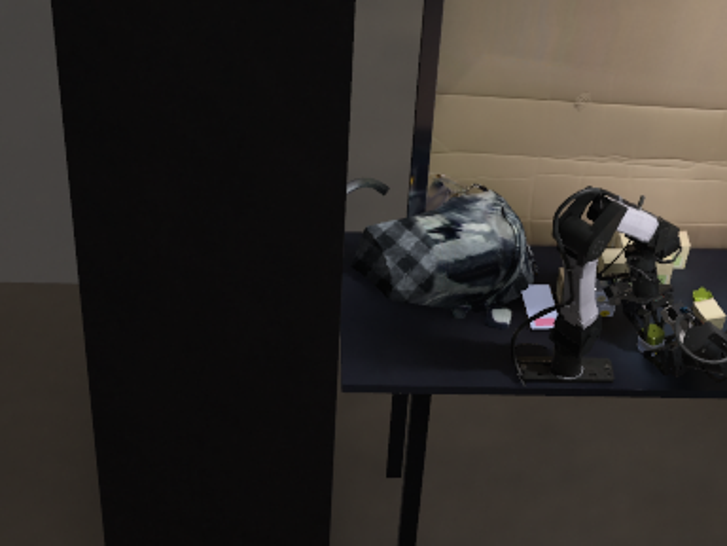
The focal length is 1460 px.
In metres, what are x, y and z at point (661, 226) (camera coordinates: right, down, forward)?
(0.607, -0.094, 2.968)

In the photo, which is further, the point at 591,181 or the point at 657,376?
the point at 591,181

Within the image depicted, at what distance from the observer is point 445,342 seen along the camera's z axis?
10.250 ft

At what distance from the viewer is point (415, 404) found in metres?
3.063

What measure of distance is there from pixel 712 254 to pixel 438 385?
81.4 cm

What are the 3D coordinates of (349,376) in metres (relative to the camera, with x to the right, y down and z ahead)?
(-0.029, 0.214, 3.027)

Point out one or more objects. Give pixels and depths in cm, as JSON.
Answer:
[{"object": "checked bag", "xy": [462, 266], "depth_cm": 316.5}]

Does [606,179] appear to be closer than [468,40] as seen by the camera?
No

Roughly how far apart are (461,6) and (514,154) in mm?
393

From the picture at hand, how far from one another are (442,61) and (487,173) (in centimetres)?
31.0

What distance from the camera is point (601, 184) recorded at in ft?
10.866

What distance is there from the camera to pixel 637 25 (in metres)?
3.055

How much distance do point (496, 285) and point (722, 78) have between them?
0.654 metres

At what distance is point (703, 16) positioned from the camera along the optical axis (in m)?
3.038

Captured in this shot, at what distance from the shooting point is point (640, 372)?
307.8cm

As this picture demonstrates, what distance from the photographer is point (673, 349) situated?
3.013 meters

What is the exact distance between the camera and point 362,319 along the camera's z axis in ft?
10.399
